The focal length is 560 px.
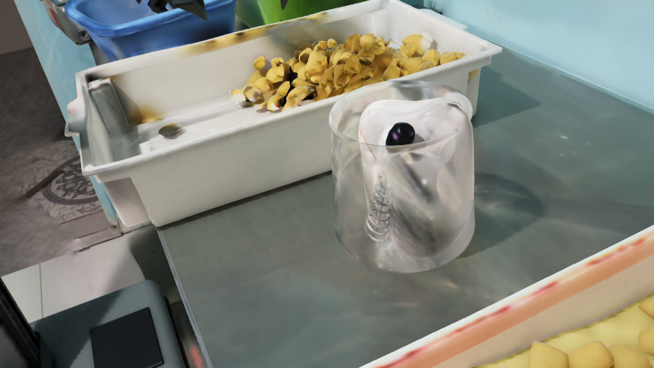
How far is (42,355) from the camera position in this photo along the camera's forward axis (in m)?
1.254

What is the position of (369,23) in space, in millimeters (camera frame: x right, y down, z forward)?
(68, -256, 891)

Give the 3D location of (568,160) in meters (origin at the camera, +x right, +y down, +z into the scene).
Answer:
(0.274, -0.026, 0.633)

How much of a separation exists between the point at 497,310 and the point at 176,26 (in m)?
0.773

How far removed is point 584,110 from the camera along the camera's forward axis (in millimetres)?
720

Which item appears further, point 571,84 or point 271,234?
point 571,84

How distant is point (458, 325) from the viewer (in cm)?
33.6

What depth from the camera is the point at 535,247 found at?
524 mm

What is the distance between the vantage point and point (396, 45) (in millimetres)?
876

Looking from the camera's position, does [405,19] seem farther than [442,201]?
Yes

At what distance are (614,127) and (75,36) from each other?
3.332 ft

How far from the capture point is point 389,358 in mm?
322

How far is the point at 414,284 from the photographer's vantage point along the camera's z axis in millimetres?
502

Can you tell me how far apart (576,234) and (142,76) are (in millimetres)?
605

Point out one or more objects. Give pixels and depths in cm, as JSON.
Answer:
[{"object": "clear plastic jar", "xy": [386, 200], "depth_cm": 47.1}]

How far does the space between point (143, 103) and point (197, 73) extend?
0.295 feet

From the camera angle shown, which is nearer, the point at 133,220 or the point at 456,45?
the point at 133,220

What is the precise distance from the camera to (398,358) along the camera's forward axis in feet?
1.056
